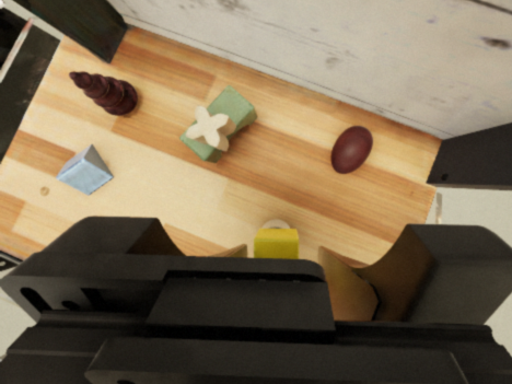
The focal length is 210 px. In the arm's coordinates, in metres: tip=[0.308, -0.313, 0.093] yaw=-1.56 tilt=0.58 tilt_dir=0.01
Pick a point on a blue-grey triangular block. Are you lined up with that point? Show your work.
Blue-grey triangular block: at (84, 173)
Going straight down, the gripper lands at: (282, 246)
Offset right in the picture ~ -0.176 m
Offset up in the picture ~ 0.053 m
Picture right, in the arm's axes = (cos(yaw), sin(yaw)) = (cos(-1.56), sin(-1.56)) = (0.011, -1.000)
Picture up, in the arm's axes = (-sin(yaw), cos(yaw)) = (1.000, 0.011)
Move = offset right * picture right + offset up * picture up = -0.176 * (0.011, -1.000) + 0.053 * (1.000, 0.011) = (0.051, 0.177) m
New position = tip + move = (0.308, -0.313) + (0.051, 0.177) = (0.359, -0.136) m
Length of the move = sqrt(0.051**2 + 0.177**2) = 0.184 m
Lined up (within 0.02 m)? 0.184 >= 0.02, so no
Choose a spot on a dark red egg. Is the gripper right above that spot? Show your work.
Dark red egg: at (348, 158)
Going straight down, the gripper lands at: (282, 246)
Offset right in the picture ~ 0.056 m
Offset up in the picture ~ 0.071 m
Picture right, in the arm's axes = (cos(yaw), sin(yaw)) = (cos(-1.56), sin(-1.56)) = (0.011, -1.000)
Picture up, in the arm's axes = (-sin(yaw), cos(yaw)) = (1.000, 0.011)
Move = offset right * picture right + offset up * picture up = 0.056 * (0.011, -1.000) + 0.071 * (1.000, 0.011) = (0.072, -0.055) m
New position = tip + move = (0.308, -0.313) + (0.072, -0.055) = (0.380, -0.368) m
Length of the move = sqrt(0.072**2 + (-0.055)**2) = 0.091 m
Lined up (within 0.02 m)? 0.091 >= 0.02, so no
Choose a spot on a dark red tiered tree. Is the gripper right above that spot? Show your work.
Dark red tiered tree: at (118, 100)
Going straight down, the gripper lands at: (282, 246)
Offset right in the picture ~ -0.146 m
Offset up in the picture ~ 0.118 m
Picture right, in the arm's axes = (cos(yaw), sin(yaw)) = (cos(-1.56), sin(-1.56)) = (0.011, -1.000)
Picture up, in the arm's axes = (-sin(yaw), cos(yaw)) = (1.000, 0.011)
Move = offset right * picture right + offset up * picture up = -0.146 * (0.011, -1.000) + 0.118 * (1.000, 0.011) = (0.116, 0.147) m
New position = tip + move = (0.308, -0.313) + (0.116, 0.147) = (0.424, -0.166) m
Length of the move = sqrt(0.116**2 + 0.147**2) = 0.187 m
Lined up (within 0.02 m)? 0.187 >= 0.02, so no
